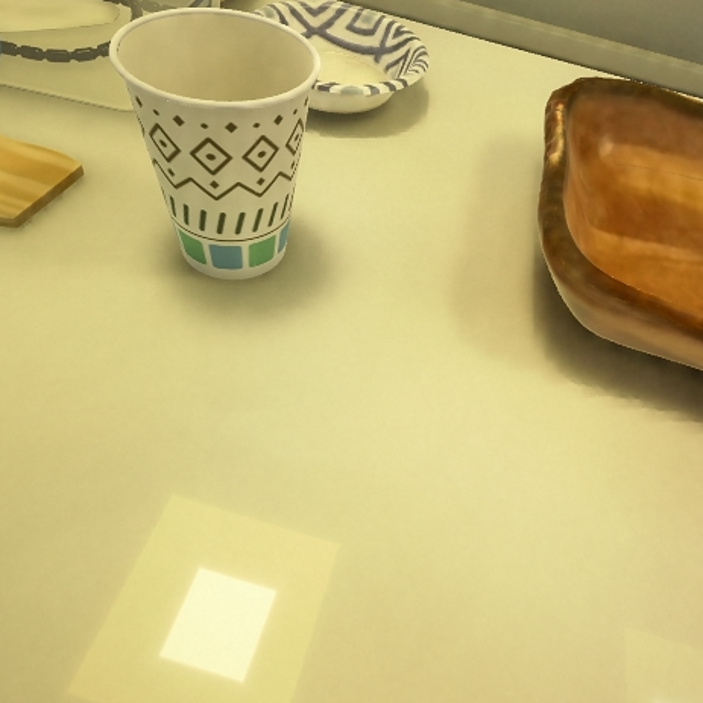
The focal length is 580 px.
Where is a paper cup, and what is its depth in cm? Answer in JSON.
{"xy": [213, 129], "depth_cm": 24.2}
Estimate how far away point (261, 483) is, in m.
0.251
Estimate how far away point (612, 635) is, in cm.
23.3
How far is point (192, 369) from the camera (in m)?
0.282
